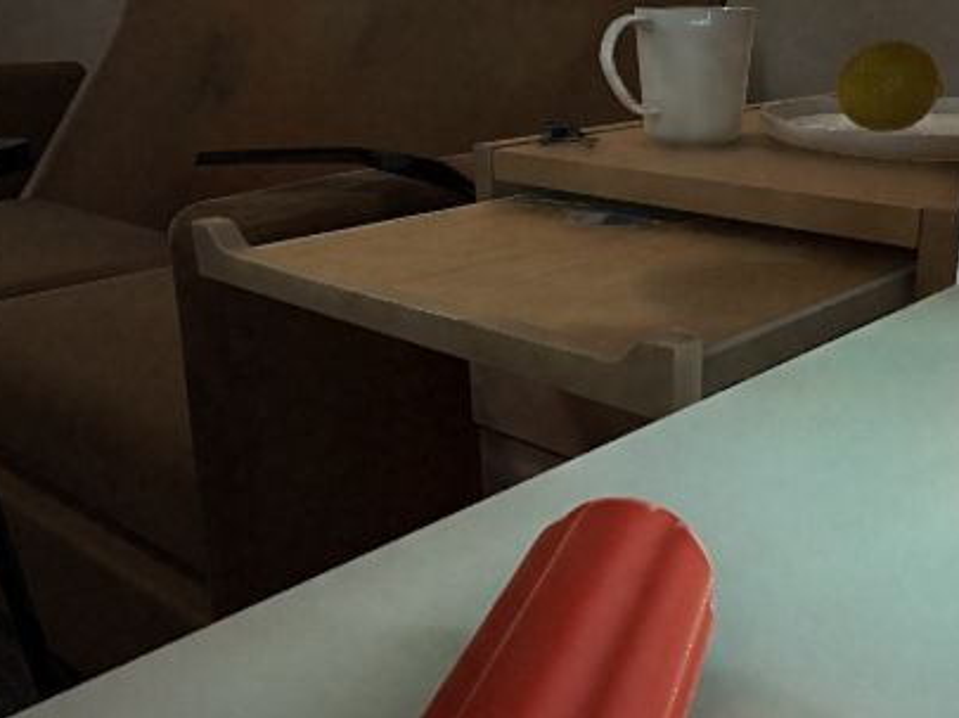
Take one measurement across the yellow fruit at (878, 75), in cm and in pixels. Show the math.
Physical size ≈ 6.6 cm
Opposite edges: (855, 52), (920, 118)
Size in pixels = √((920 − 855)² + (118 − 52)²) = 93 px
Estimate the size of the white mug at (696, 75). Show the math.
Physical size ≈ 11.2 cm
Opposite edges: (606, 75), (748, 75)
Size in pixels = 748 − 606 = 142 px
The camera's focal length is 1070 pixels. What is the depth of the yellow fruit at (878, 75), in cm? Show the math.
Depth = focal length × physical size ÷ size in pixels = 1070 × 6.6 ÷ 93 = 75.9 cm
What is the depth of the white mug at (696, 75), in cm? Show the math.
Depth = focal length × physical size ÷ size in pixels = 1070 × 11.2 ÷ 142 = 84.4 cm
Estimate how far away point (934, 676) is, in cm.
15.9
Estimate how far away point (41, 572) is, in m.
1.287
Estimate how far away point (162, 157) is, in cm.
190.1
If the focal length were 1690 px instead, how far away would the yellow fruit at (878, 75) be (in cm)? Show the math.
Depth = focal length × physical size ÷ size in pixels = 1690 × 6.6 ÷ 93 = 119.9 cm
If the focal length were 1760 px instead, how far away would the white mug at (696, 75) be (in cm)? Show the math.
Depth = focal length × physical size ÷ size in pixels = 1760 × 11.2 ÷ 142 = 138.8 cm
